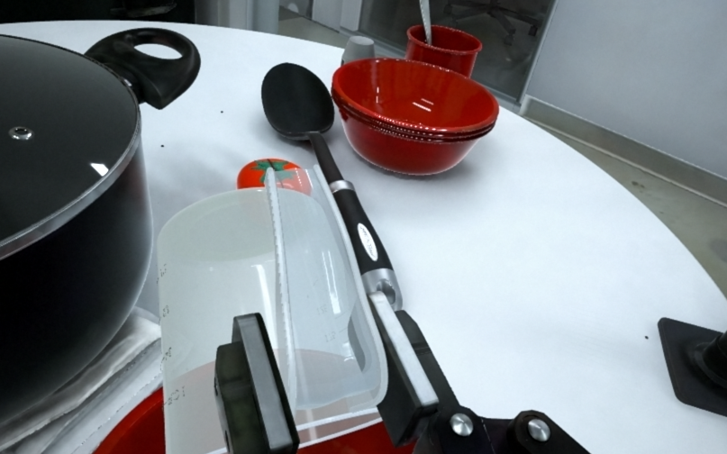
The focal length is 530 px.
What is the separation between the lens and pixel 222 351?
12.7 centimetres

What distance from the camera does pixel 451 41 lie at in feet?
2.166

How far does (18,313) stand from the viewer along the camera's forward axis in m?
0.210

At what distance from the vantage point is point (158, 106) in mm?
338

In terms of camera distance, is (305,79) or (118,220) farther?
(305,79)

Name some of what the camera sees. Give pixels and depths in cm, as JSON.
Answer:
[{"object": "lowest red bowl", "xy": [384, 149], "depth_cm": 48.6}]

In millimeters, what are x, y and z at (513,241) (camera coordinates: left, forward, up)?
(-129, 460, -13)

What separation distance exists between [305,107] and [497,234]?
24.8cm

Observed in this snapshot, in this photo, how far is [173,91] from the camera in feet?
1.102

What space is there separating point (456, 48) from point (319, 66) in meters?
0.179

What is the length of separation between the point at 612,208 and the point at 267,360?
1.609 ft

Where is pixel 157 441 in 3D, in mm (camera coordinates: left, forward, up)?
(89, 229, -93)

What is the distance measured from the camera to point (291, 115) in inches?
22.39

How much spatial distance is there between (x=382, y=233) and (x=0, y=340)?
0.284 metres

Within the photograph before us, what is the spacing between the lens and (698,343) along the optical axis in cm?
38.3

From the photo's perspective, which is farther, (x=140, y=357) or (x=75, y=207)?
(x=140, y=357)

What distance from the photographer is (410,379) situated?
0.128m

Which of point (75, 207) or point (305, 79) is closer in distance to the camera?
point (75, 207)
